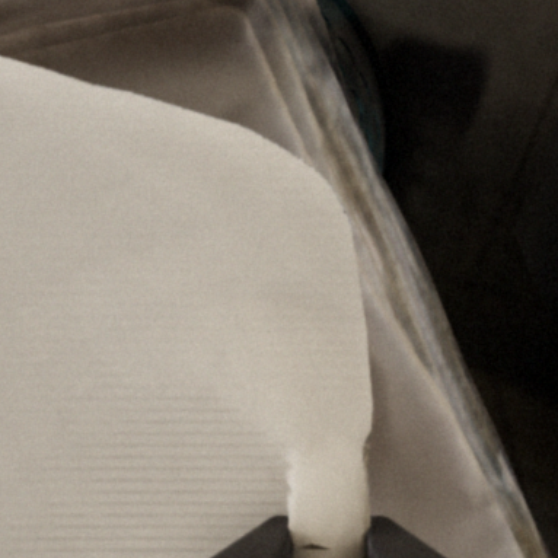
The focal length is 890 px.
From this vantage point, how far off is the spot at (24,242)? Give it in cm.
11.7
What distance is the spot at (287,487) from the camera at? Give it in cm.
10.7
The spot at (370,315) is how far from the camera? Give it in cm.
30.8
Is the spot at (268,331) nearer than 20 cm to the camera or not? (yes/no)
Yes.
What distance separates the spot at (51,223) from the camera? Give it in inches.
4.5
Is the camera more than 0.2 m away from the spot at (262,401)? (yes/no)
No.
